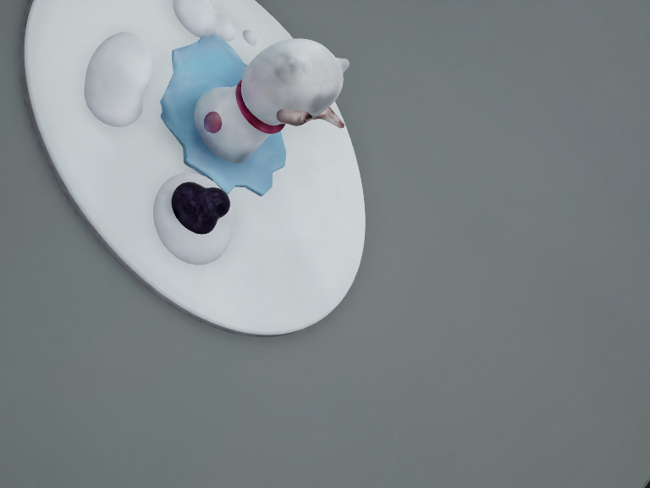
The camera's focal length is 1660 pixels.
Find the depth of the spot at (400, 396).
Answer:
approx. 41.9cm
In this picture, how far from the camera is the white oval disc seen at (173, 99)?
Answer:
approx. 39.9cm
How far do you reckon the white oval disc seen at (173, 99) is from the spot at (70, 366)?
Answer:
approx. 8.3cm
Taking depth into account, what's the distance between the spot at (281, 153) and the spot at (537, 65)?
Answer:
approx. 15.8cm
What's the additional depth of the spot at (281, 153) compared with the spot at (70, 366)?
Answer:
approx. 7.4cm
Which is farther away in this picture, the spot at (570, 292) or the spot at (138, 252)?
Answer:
the spot at (570, 292)
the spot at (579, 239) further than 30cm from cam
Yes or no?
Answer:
yes
